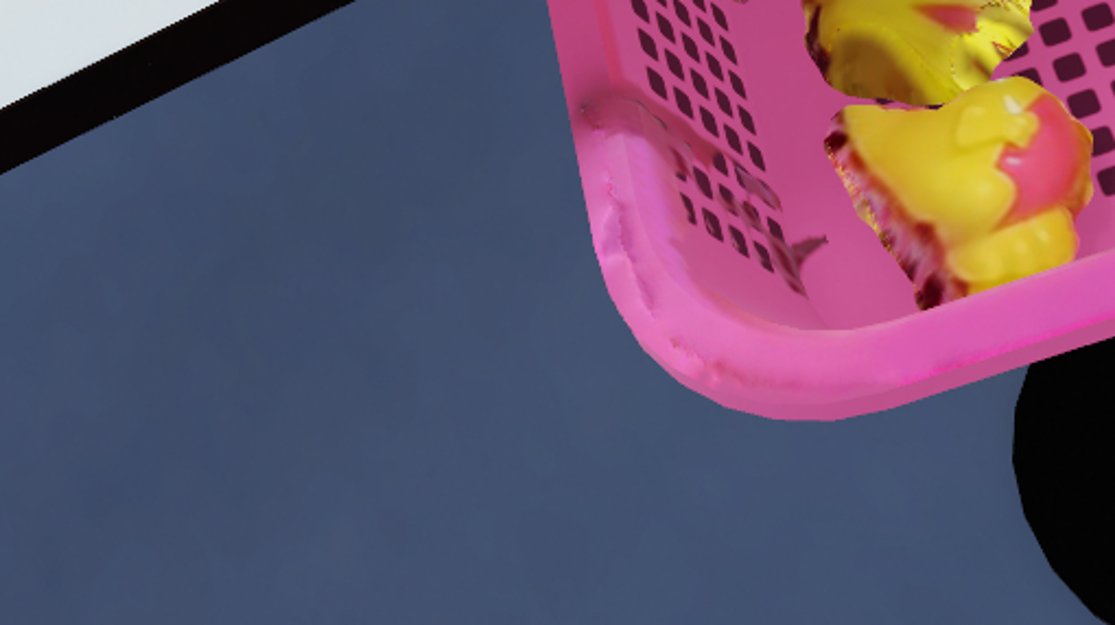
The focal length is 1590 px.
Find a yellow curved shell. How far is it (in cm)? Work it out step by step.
Pixel: (860, 12)
Endpoints: (806, 20), (1029, 20)
Apparent size = 1029 - 806 = 223 px
True size ≈ 6.5 cm
Distance from the camera = focal length × true size / apparent size = 1590 × 6.5 / 223 = 46.3 cm
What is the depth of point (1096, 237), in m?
0.43
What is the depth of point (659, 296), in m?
0.37
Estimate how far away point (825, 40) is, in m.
0.46
